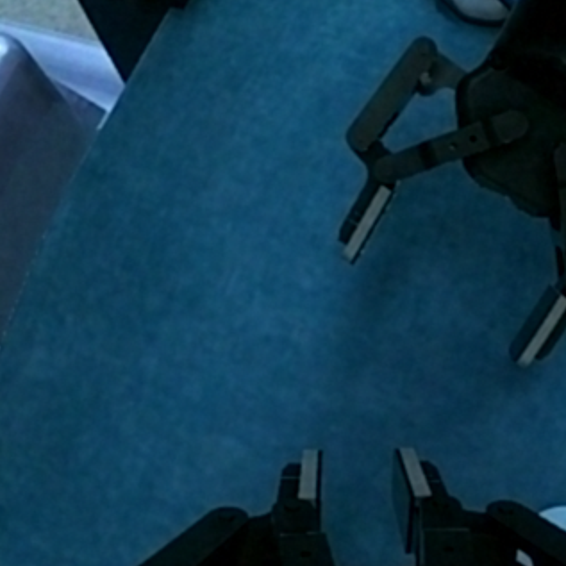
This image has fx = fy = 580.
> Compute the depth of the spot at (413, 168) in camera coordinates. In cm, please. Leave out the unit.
24.1
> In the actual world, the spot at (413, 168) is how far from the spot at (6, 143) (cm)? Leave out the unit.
30.6
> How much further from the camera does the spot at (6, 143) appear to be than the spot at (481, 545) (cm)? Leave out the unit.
24.3
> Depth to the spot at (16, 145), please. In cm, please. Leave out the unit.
40.5
